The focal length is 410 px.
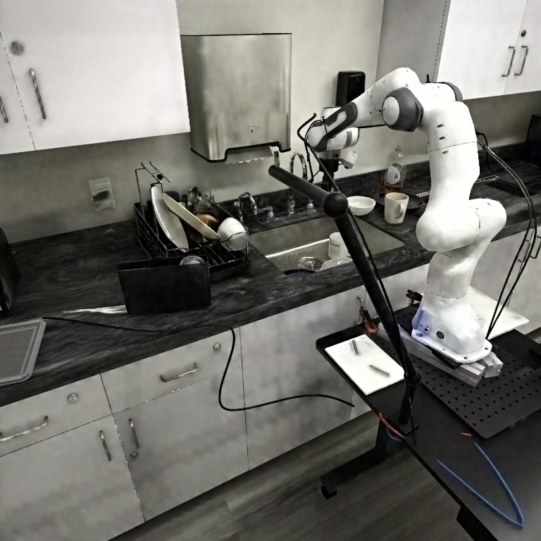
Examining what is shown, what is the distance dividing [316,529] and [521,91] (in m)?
1.97

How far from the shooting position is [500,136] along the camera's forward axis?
2.38 metres

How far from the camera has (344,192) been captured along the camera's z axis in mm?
1974

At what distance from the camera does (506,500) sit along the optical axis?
2.750 feet

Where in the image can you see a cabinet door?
[177, 456]

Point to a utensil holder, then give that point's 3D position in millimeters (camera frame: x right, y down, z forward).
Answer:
[193,292], at (-220, 63, 1174)

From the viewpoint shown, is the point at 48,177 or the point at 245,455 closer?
the point at 48,177

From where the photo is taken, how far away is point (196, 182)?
1.61 m

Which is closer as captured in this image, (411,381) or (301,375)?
(411,381)

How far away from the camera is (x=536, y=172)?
2.29m

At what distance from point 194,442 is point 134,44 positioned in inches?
46.58

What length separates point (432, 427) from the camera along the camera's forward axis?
3.263 ft

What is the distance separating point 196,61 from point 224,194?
535 mm

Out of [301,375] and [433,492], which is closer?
[301,375]

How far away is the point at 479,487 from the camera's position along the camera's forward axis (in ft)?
2.83

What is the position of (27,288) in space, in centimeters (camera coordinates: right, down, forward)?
(-78.5, 5.8, 132.6)

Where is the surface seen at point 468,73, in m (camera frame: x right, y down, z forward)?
(0.766, -0.761, 1.588)

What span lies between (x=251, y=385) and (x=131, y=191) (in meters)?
0.82

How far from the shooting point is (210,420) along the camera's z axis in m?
1.35
